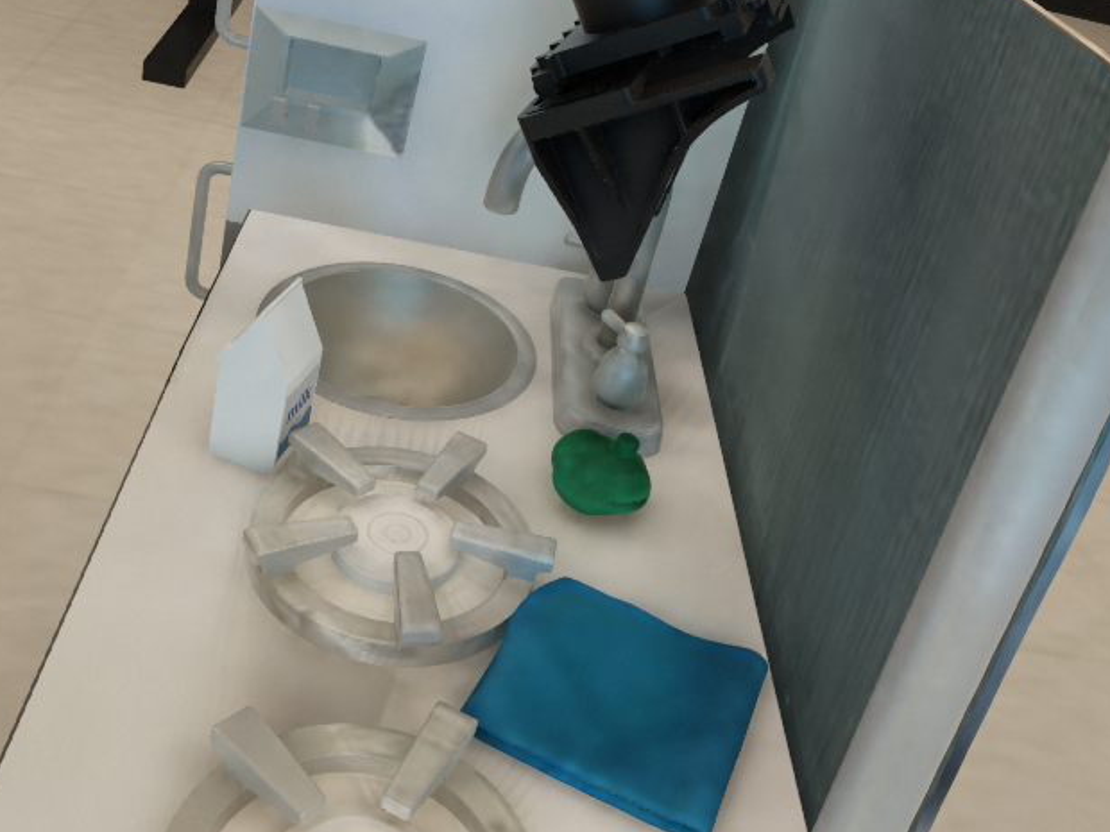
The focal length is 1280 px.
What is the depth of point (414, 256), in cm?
82.3
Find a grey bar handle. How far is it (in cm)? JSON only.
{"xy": [224, 22], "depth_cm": 81.6}
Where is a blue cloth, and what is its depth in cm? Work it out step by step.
Pixel: (640, 754)
Endpoints: (494, 655), (739, 752)
Span in the image = sqrt((739 - 494)^2 + (752 - 655)^2) = 264 px
True span: about 10.6 cm
Depth = focal length * true span / span in the image = 1280 * 10.6 / 264 = 51.4 cm
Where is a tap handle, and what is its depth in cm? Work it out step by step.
Pixel: (625, 371)
Endpoints: (615, 409), (628, 322)
Span in the image = sqrt((628 - 615)^2 + (409 - 322)^2) = 88 px
True span: about 4.9 cm
Depth = focal length * true span / span in the image = 1280 * 4.9 / 88 = 71.3 cm
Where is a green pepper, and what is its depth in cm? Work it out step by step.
Pixel: (620, 482)
Endpoints: (553, 471), (648, 471)
Span in the image = 648 - 553 = 95 px
True span: about 4.7 cm
Depth = focal length * true span / span in the image = 1280 * 4.7 / 95 = 63.3 cm
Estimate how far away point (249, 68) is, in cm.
78.0
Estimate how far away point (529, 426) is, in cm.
68.9
